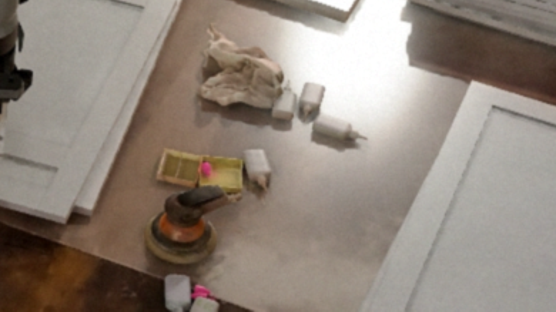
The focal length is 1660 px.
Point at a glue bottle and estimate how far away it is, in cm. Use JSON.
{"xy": [332, 130], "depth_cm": 298.0}
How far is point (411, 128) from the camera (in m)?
3.026
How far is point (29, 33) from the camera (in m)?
3.126
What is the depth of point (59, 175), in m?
2.814
